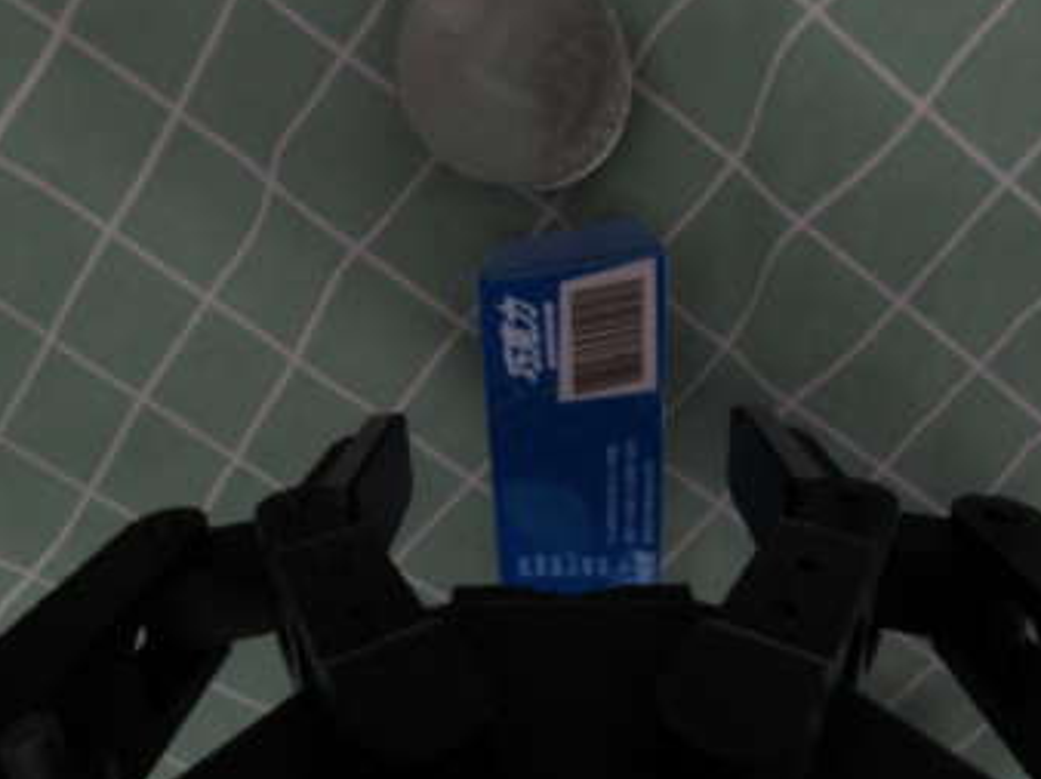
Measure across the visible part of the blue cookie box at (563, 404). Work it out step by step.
Actual size: about 4.8 cm
Edges: (487, 404), (665, 404)
Apparent size = 665 - 487 = 178 px
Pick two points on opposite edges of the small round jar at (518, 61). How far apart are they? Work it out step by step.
Actual size: about 5.9 cm
Edges: (394, 61), (618, 61)
Apparent size = 618 - 394 = 224 px
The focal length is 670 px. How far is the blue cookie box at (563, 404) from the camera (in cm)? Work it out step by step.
Distance = focal length * actual size / apparent size = 670 * 4.8 / 178 = 18.1 cm
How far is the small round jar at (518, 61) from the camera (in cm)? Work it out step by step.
Distance = focal length * actual size / apparent size = 670 * 5.9 / 224 = 17.6 cm
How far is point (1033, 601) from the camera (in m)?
0.08
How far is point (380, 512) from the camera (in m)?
0.13
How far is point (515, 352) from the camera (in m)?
0.18
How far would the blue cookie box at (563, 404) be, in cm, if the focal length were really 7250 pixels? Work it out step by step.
Distance = focal length * actual size / apparent size = 7250 * 4.8 / 178 = 195.5 cm
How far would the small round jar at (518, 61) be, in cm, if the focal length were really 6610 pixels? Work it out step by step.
Distance = focal length * actual size / apparent size = 6610 * 5.9 / 224 = 174.1 cm
